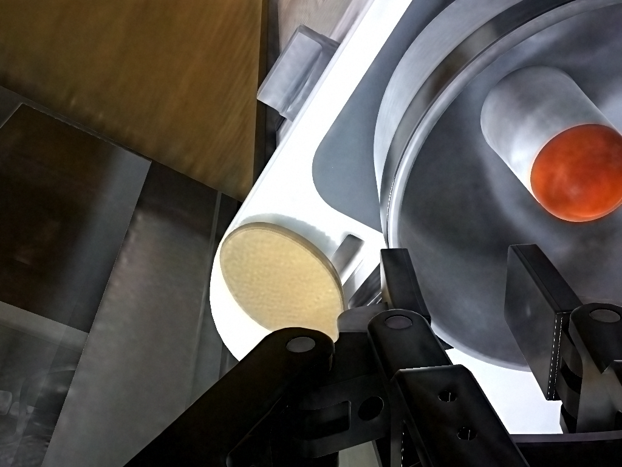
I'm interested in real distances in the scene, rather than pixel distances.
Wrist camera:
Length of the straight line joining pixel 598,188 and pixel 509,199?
About 71 mm.

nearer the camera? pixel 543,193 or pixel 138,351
Pixel 543,193.

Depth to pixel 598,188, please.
About 181 mm.

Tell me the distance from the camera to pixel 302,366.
About 113 mm.

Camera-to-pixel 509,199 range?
About 252 mm.

